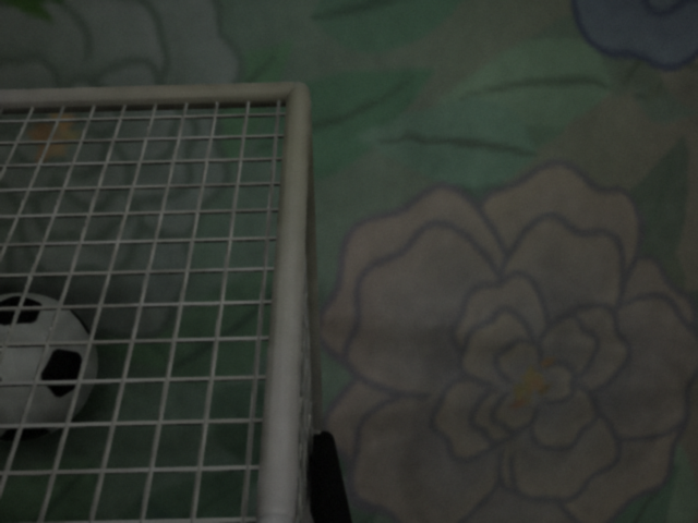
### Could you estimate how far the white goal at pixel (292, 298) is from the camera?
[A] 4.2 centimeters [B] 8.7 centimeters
[B]

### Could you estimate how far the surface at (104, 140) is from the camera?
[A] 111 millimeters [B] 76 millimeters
[A]

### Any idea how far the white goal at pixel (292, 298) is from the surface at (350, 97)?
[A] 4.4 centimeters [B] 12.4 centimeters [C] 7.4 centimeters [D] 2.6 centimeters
[B]

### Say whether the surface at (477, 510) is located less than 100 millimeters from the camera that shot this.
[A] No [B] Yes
[A]

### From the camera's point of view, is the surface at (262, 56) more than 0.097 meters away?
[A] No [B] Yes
[B]

